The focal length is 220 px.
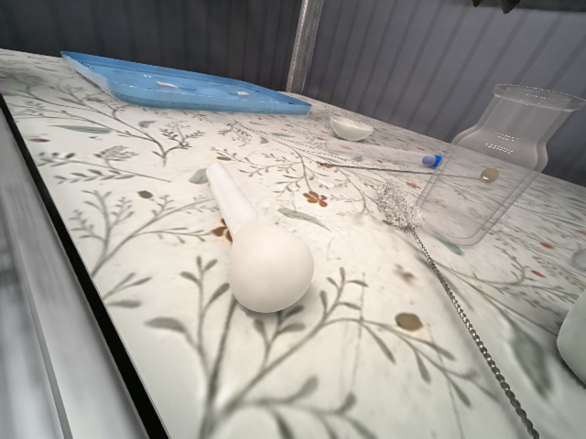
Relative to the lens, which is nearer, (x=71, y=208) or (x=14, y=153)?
(x=71, y=208)

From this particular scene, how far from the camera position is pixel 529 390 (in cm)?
6.9

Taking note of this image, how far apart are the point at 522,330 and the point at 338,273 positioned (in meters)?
0.08

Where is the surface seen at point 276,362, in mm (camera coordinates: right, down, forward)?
(-5, 39, 61)

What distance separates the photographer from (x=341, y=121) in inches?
13.66

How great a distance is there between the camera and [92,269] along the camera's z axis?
0.236 feet

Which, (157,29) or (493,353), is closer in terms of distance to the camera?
(493,353)

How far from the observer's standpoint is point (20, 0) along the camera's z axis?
35.3 centimetres

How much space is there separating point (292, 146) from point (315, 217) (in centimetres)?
13.4

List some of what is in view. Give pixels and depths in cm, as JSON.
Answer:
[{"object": "evaporating dish", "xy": [341, 129], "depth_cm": 30.5}, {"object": "clear test tube", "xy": [384, 151], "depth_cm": 26.2}, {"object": "blue plastic box lid", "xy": [188, 95], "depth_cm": 25.2}, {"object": "pestle", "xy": [261, 283], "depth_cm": 5.7}, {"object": "test tube brush", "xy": [393, 198], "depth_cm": 14.8}]

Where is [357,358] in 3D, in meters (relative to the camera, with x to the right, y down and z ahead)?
(0.019, 0.042, 0.066)

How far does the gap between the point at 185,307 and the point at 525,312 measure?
141mm

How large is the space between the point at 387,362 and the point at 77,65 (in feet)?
1.37

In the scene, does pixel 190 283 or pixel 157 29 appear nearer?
pixel 190 283

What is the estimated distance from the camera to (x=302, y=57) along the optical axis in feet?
2.50

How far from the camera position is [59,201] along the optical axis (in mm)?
94

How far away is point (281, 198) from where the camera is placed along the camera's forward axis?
0.454 feet

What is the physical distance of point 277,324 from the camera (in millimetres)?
70
